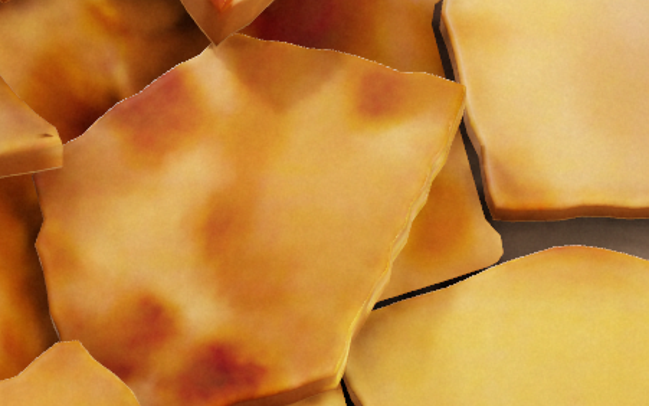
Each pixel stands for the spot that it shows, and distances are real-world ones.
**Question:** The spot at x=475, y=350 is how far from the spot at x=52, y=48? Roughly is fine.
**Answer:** 5 centimeters.

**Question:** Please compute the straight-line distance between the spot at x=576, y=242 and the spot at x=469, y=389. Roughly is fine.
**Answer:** 2 centimeters.

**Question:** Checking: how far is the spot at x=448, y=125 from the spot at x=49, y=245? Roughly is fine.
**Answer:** 4 centimeters.

